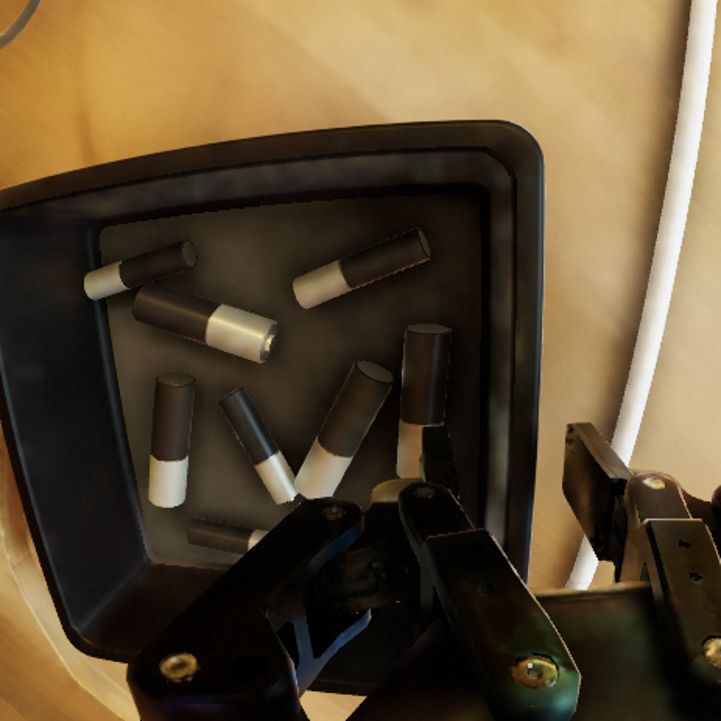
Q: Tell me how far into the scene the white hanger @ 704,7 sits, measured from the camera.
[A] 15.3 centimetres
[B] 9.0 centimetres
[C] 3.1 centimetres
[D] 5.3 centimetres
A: A
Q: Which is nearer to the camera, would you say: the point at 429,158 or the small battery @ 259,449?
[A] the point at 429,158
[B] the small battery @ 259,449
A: A
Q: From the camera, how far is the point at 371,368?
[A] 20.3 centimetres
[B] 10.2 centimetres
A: A
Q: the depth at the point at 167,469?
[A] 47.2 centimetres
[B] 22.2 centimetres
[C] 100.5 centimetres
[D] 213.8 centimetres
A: B
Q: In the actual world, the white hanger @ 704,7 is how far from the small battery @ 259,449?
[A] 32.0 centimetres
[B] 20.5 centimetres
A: B
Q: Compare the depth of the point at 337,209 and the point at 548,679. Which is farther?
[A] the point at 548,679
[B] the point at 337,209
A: B
